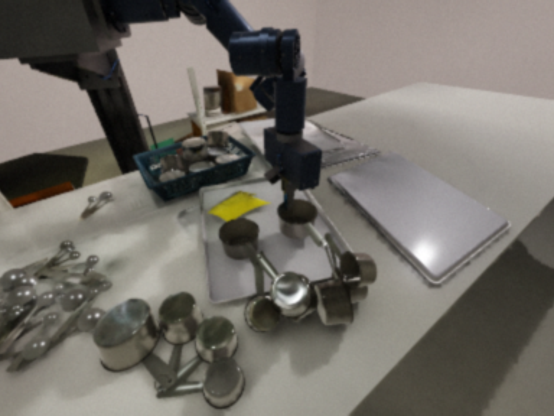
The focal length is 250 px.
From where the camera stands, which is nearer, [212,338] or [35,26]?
[212,338]

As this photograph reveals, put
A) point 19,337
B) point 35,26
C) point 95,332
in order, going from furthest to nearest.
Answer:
point 35,26 > point 19,337 > point 95,332

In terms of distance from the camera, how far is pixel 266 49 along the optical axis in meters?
0.39

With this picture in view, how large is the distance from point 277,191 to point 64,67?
2.577 feet

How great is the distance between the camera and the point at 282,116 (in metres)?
0.45

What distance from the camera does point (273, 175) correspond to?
0.52m

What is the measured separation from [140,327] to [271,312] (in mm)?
205

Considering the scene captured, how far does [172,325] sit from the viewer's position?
38.8 cm

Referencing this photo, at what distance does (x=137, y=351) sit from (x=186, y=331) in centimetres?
7.6

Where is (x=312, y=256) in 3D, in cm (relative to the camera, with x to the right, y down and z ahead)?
(7.4, 10.4, 55.7)

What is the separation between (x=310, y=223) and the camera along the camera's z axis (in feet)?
1.79

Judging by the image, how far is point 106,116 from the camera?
95.7cm

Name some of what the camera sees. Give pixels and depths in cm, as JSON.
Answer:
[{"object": "measuring spoon", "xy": [58, 273], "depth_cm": 49.7}, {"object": "silver tray", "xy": [407, 217], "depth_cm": 63.7}, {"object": "blue basket", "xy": [245, 161], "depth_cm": 79.8}]

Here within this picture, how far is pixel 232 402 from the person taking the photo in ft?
1.13

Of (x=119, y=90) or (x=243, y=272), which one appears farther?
(x=119, y=90)

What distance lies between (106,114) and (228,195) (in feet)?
2.22

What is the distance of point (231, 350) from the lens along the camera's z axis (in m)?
0.39

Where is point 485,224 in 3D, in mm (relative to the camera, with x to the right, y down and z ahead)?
(467, 37, 619)
